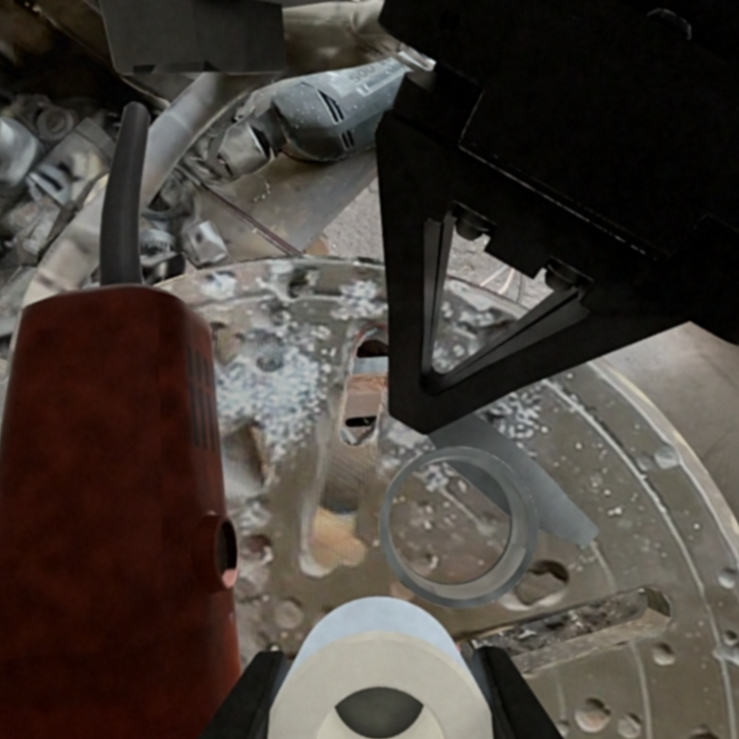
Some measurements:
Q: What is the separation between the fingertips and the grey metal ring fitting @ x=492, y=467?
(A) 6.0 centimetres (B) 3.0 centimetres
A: A
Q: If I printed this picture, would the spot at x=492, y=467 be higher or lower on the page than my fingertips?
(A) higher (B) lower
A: A
